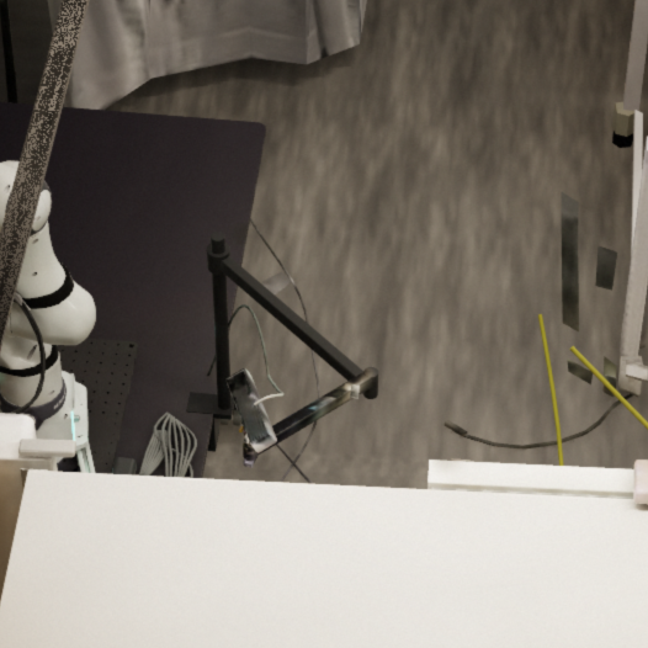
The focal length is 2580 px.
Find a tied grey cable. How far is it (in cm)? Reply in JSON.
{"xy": [157, 439], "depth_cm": 471.7}
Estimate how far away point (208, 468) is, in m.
5.756
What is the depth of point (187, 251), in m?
5.103
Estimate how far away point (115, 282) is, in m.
5.031
